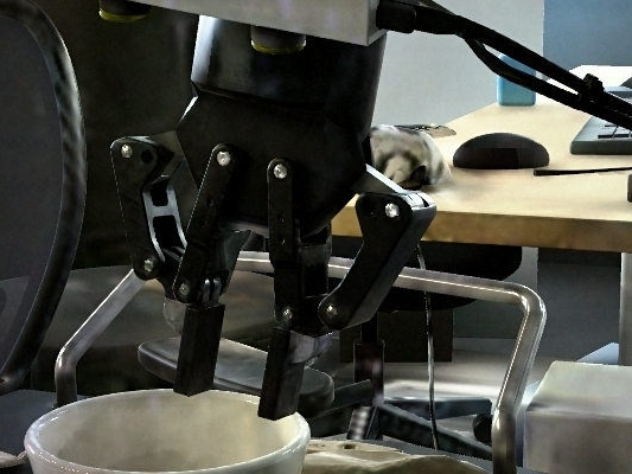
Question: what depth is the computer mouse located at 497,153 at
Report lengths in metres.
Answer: ~1.80 m

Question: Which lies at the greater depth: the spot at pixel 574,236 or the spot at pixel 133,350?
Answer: The spot at pixel 133,350

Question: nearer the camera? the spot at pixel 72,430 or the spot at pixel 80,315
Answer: The spot at pixel 72,430

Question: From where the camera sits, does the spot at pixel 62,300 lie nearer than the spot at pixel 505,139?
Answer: No

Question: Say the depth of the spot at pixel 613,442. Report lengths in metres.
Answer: ~2.10 m

